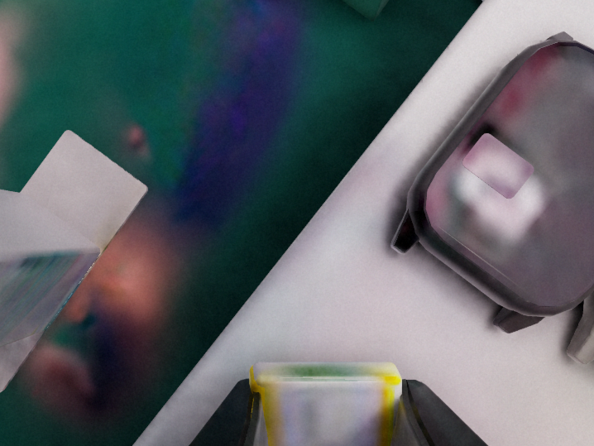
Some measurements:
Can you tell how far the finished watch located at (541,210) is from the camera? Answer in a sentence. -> I'd estimate 11.4 centimetres.
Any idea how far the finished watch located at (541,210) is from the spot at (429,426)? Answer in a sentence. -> That's roughly 4.6 centimetres.
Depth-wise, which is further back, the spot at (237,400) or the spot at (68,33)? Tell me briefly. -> Looks like the spot at (68,33).
